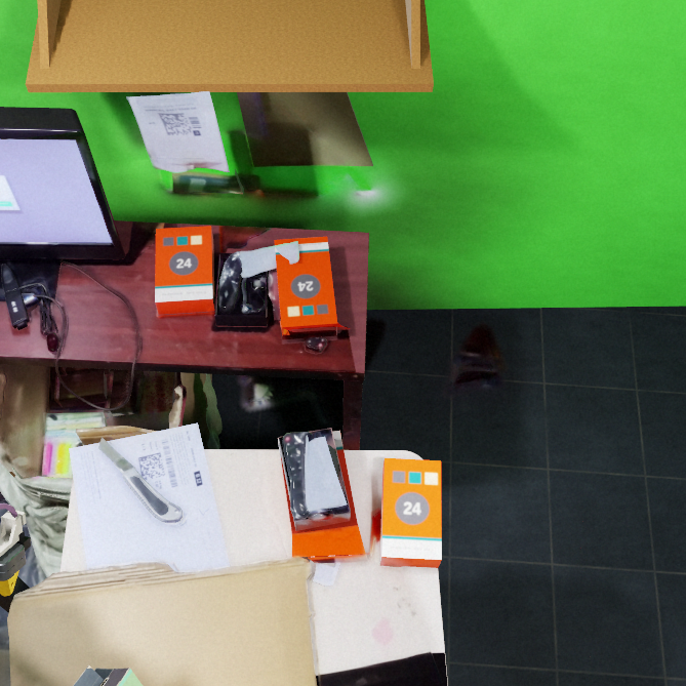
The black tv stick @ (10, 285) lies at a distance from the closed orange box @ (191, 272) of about 1.1 ft.
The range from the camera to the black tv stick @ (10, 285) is 5.5 ft.
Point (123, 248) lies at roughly 5.7 ft from the camera.
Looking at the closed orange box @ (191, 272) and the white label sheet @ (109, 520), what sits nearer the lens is the white label sheet.
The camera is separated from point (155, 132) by 5.3 ft.
